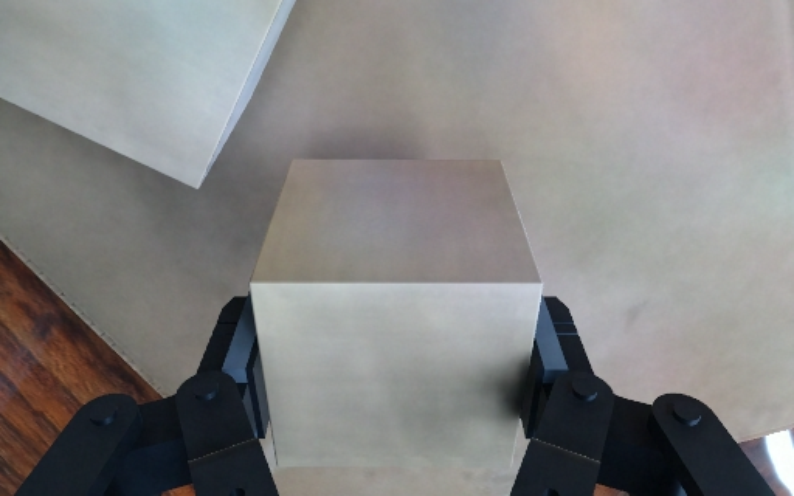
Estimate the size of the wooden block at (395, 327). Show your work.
True span: about 8.1 cm
Opposite edges: (395, 160), (395, 466)
Span in pixels = 466 - 160 = 306 px
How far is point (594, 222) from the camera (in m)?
0.219
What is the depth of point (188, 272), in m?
0.237
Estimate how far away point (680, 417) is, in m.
0.114
